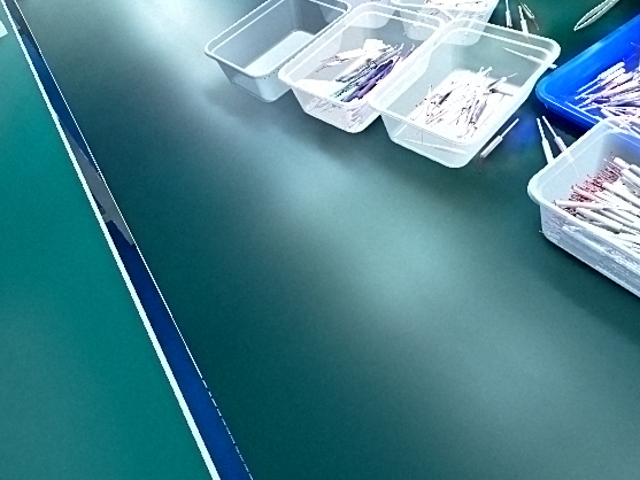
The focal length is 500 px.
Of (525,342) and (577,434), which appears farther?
(525,342)

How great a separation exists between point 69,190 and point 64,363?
0.261 meters

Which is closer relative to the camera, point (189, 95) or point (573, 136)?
point (573, 136)

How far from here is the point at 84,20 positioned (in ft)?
3.047

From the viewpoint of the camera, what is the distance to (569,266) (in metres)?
0.515

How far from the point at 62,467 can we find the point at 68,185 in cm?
37.4

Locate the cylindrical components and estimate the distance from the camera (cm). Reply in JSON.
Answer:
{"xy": [622, 206], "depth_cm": 50.2}

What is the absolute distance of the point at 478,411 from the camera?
45.2 centimetres

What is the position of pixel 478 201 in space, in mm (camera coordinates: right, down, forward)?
(163, -44, 567)

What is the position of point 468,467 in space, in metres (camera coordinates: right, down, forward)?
(0.108, 0.172, 0.430)

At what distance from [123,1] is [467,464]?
98.4 centimetres

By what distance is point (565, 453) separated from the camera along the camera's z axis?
0.430 metres

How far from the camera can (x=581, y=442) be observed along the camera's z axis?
43.4 cm

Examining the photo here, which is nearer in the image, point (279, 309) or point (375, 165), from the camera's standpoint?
point (279, 309)

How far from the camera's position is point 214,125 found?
69.2 cm

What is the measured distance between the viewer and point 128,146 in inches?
27.25

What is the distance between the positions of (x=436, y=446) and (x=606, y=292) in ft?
0.679

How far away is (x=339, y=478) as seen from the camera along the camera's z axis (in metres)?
0.432
